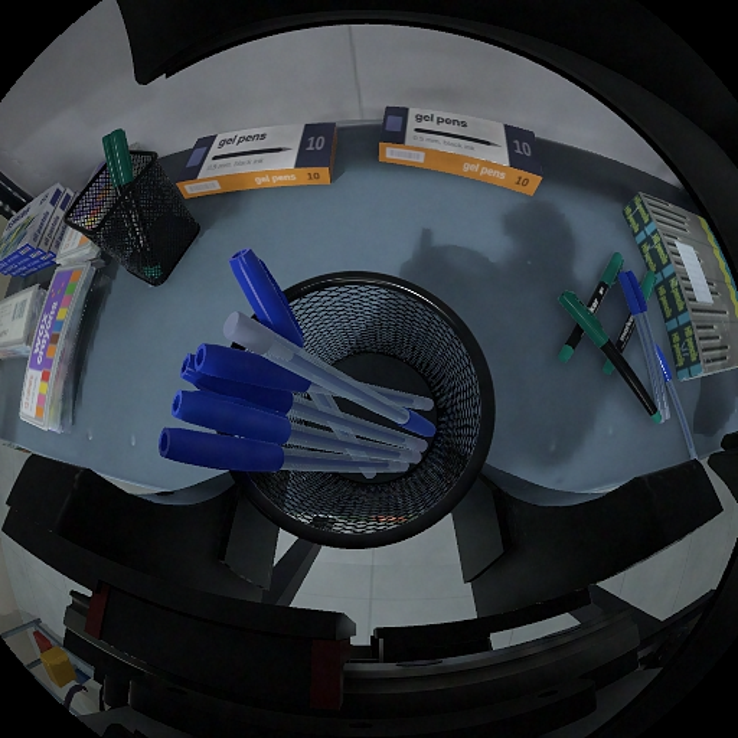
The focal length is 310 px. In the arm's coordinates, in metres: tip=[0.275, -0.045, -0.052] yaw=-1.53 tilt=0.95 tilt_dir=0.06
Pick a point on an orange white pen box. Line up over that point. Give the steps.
Orange white pen box: at (209, 173)
Where the gripper would land: (365, 444)
Gap right in the picture ≈ -0.152 m
Gap up in the picture ≈ 0.237 m
Picture right, in the arm's axes = (cos(yaw), sin(yaw)) = (cos(-1.53), sin(-1.53)) = (0.041, -0.999)
Picture up, in the arm's axes = (-sin(yaw), cos(yaw)) = (0.999, 0.041)
Move = gap right · picture right + gap up · picture up = -0.152 · (0.041, -0.999) + 0.237 · (0.999, 0.041) = (0.231, 0.162) m
Target = tip + move = (0.275, -0.045) + (0.231, 0.162) = (0.506, 0.117) m
Length of the move = √(0.231² + 0.162²) = 0.282 m
Already lined up (within 0.02 m)? 0.282 ≥ 0.02, so no
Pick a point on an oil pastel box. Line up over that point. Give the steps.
Oil pastel box: at (49, 214)
Where the gripper would land: (365, 444)
Gap right in the picture ≈ -0.384 m
Gap up in the picture ≈ 0.230 m
Picture right, in the arm's axes = (cos(yaw), sin(yaw)) = (cos(-1.53), sin(-1.53)) = (0.041, -0.999)
Picture up, in the arm's axes = (-sin(yaw), cos(yaw)) = (0.999, 0.041)
Move = gap right · picture right + gap up · picture up = -0.384 · (0.041, -0.999) + 0.230 · (0.999, 0.041) = (0.214, 0.393) m
Target = tip + move = (0.275, -0.045) + (0.214, 0.393) = (0.489, 0.348) m
Length of the move = √(0.214² + 0.393²) = 0.447 m
Already lined up (within 0.02 m)? 0.447 ≥ 0.02, so no
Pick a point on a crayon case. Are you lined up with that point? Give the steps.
Crayon case: at (42, 397)
Where the gripper would land: (365, 444)
Gap right in the picture ≈ -0.306 m
Gap up in the picture ≈ 0.016 m
Picture right, in the arm's axes = (cos(yaw), sin(yaw)) = (cos(-1.53), sin(-1.53)) = (0.041, -0.999)
Picture up, in the arm's axes = (-sin(yaw), cos(yaw)) = (0.999, 0.041)
Move = gap right · picture right + gap up · picture up = -0.306 · (0.041, -0.999) + 0.016 · (0.999, 0.041) = (0.003, 0.306) m
Target = tip + move = (0.275, -0.045) + (0.003, 0.306) = (0.278, 0.261) m
Length of the move = √(0.003² + 0.306²) = 0.306 m
Lined up (within 0.02 m)? 0.306 ≥ 0.02, so no
